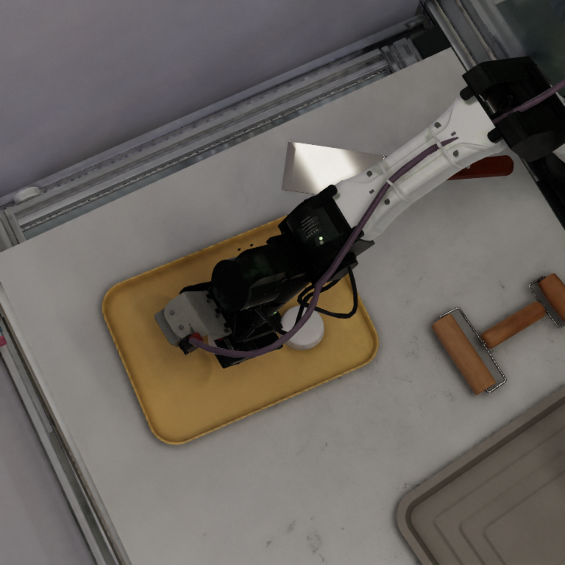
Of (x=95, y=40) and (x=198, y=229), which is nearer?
(x=95, y=40)

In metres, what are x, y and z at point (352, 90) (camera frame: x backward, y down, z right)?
(-1.554, -0.275, 0.101)

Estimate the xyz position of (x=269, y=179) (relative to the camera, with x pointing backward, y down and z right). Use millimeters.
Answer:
(-1461, -139, -17)

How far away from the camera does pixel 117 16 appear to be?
1202 mm

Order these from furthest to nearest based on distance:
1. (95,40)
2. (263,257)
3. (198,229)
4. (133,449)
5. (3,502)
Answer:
(198,229) → (133,449) → (95,40) → (263,257) → (3,502)

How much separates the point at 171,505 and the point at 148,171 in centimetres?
45.3

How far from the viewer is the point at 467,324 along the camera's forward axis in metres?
1.418

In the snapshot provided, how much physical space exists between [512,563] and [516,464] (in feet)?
0.398

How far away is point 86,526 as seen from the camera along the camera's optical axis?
4.329 ft

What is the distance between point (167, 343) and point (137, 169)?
0.253 metres

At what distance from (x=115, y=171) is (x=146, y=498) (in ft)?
1.460

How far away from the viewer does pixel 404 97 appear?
4.955 feet

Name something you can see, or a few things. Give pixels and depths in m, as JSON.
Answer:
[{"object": "wooden double-ended rolling pin", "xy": [537, 312], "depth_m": 1.401}]

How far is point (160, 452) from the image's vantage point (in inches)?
52.90

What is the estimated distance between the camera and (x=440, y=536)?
52.53 inches

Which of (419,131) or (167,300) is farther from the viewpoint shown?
(419,131)

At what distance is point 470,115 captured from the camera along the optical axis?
107.8cm

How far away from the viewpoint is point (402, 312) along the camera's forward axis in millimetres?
1418
